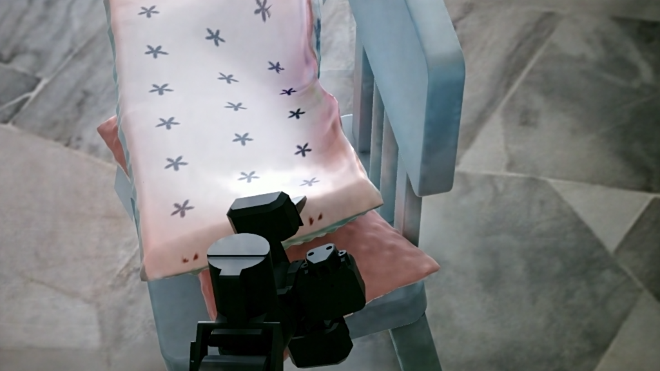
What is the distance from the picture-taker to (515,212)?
246.6 centimetres

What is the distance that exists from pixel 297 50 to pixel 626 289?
0.572 metres

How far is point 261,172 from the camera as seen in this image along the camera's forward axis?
1956mm

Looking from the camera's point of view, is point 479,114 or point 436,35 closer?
point 436,35

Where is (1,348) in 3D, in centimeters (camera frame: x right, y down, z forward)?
(-43.0, 21.4, 245.3)

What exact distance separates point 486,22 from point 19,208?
72.0cm

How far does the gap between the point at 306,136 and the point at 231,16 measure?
0.207 meters

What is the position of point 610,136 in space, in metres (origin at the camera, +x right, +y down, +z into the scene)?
(0.378, -0.066, 2.529)

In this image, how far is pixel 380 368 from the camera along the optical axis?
233.1 centimetres

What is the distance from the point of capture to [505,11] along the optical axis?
2727 mm

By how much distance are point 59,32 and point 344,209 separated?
1.103 m

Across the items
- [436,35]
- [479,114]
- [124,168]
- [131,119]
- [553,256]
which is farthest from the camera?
[479,114]

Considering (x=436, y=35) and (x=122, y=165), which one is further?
(x=122, y=165)

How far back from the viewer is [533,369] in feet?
7.519

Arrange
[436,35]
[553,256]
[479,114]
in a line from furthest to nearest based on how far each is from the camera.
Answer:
[479,114] → [553,256] → [436,35]

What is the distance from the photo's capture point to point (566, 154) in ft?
8.268

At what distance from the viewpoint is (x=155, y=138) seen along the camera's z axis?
1.986 metres

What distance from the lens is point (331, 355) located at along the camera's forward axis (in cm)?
181.8

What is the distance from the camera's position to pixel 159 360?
2397 mm

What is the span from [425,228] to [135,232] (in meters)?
0.400

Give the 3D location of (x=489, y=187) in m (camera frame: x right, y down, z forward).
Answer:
(0.213, 0.002, 2.503)

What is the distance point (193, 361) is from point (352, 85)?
1.055 meters

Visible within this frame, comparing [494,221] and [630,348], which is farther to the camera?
[494,221]
